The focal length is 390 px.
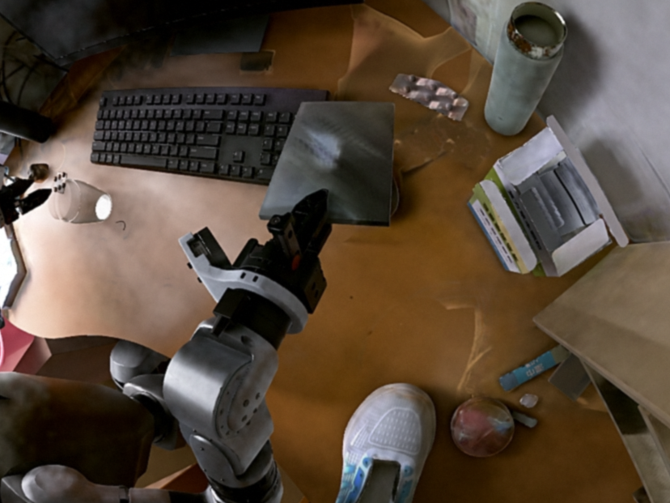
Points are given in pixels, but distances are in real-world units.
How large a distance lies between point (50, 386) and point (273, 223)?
0.40 m

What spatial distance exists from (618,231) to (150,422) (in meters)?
0.61

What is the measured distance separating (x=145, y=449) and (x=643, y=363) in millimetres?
588

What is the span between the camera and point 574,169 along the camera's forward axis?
330mm

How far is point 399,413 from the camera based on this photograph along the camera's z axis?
41.4 centimetres

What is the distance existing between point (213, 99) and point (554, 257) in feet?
1.56

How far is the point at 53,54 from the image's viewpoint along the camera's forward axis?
48.5cm

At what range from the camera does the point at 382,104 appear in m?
0.42

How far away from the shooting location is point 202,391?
0.21 m

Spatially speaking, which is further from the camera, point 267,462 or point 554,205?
point 554,205

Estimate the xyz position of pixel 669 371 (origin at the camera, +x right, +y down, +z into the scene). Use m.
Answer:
(0.176, 0.065, 0.149)

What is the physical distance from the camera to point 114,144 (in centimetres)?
56.9

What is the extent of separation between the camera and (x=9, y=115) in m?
0.55

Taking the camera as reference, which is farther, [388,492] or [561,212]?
[388,492]

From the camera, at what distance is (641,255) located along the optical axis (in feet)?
1.02

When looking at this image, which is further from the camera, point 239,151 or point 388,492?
point 239,151

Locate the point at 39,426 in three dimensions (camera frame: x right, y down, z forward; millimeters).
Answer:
(-306, 186, 302)

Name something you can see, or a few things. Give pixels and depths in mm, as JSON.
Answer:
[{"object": "black keyboard", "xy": [168, 125], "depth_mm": 535}, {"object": "clear container", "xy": [82, 205], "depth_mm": 516}, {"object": "grey thermos flask", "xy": [536, 47], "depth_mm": 244}, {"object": "grey rectangular slab", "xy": [363, 150], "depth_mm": 364}, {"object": "medicine box", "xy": [510, 228], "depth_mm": 332}, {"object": "white blue shoe", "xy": [399, 449], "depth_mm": 406}]
